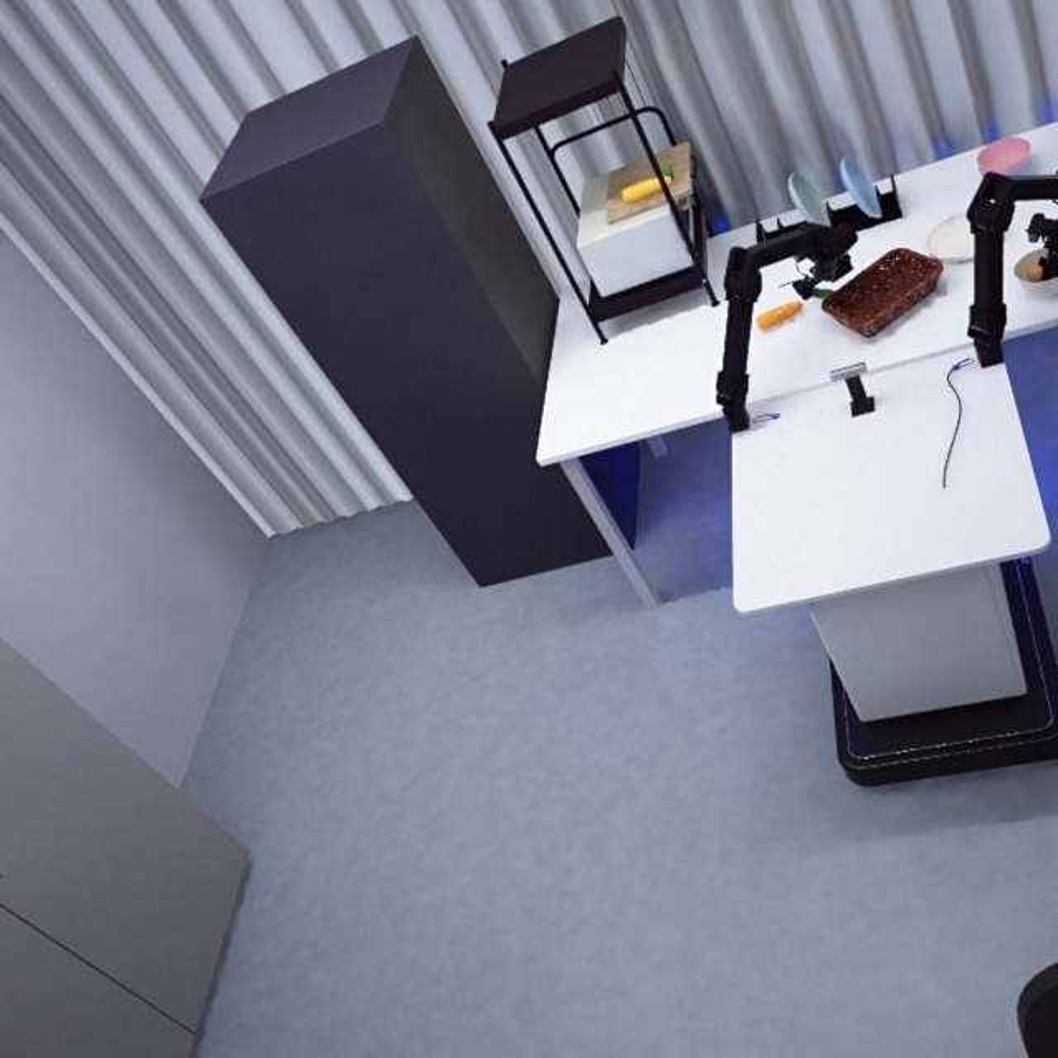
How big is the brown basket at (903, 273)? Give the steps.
Real size ~ 29.3 cm
Opposite edges: (841, 323), (929, 257)
Size in pixels = sqrt((929 - 841)**2 + (323 - 257)**2) = 110 px
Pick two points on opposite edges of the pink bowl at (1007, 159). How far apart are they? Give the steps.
Real size ~ 15.1 cm
Opposite edges: (977, 155), (1031, 155)
Size in pixels = 1031 - 977 = 54 px
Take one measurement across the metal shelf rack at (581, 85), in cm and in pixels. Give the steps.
Real size ~ 78.4 cm
Opposite edges: (544, 48), (656, 302)
Size in pixels = sqrt((656 - 544)**2 + (302 - 48)**2) = 278 px
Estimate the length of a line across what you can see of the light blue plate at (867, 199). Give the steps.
Real size ~ 20.4 cm
Opposite edges: (841, 160), (879, 216)
Size in pixels = sqrt((879 - 841)**2 + (216 - 160)**2) = 68 px
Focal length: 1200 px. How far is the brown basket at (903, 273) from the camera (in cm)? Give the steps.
Depth = focal length * real size / size in pixels = 1200 * 29.3 / 110 = 319.6 cm
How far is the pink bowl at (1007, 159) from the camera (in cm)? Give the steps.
Depth = focal length * real size / size in pixels = 1200 * 15.1 / 54 = 335.6 cm
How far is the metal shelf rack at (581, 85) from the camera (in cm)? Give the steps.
Depth = focal length * real size / size in pixels = 1200 * 78.4 / 278 = 338.4 cm
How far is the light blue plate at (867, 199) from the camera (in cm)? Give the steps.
Depth = focal length * real size / size in pixels = 1200 * 20.4 / 68 = 360.0 cm
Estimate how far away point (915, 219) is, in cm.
340.0
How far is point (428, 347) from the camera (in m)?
3.596
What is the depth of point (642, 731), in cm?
357.5
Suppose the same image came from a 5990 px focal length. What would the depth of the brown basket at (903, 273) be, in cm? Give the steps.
Depth = focal length * real size / size in pixels = 5990 * 29.3 / 110 = 1595.5 cm
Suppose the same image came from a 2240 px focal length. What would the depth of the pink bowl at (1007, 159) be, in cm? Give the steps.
Depth = focal length * real size / size in pixels = 2240 * 15.1 / 54 = 626.4 cm
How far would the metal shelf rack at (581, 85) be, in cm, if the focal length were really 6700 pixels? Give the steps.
Depth = focal length * real size / size in pixels = 6700 * 78.4 / 278 = 1889.5 cm
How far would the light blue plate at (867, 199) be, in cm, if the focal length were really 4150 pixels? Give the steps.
Depth = focal length * real size / size in pixels = 4150 * 20.4 / 68 = 1245.0 cm
